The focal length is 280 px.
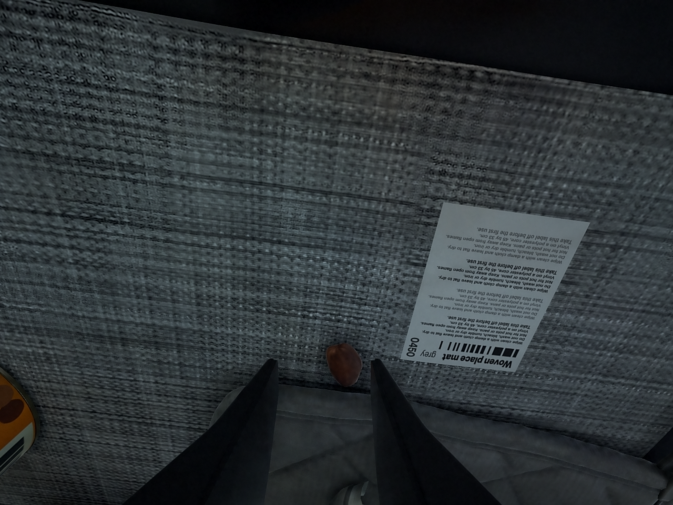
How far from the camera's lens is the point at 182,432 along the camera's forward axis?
12.7 centimetres

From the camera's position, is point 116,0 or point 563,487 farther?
point 563,487

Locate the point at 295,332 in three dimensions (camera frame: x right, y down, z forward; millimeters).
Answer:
(-15, 30, 104)

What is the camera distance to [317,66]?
0.07m

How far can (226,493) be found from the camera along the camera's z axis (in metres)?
0.05

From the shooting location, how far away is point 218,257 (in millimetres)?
93

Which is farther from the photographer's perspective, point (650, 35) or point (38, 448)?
point (38, 448)

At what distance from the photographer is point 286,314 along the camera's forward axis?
101 millimetres

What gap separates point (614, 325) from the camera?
0.323 feet

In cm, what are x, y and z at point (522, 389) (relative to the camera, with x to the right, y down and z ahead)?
(7.4, 5.4, 11.1)

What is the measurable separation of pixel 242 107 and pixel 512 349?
0.395 feet

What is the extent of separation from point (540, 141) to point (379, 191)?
4.5cm

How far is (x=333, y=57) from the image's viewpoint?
70mm

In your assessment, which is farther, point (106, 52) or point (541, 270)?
point (541, 270)

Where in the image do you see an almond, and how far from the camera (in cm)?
[342,361], 9.8 cm

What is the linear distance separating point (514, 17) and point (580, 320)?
96 millimetres

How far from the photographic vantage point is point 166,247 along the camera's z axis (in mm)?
92
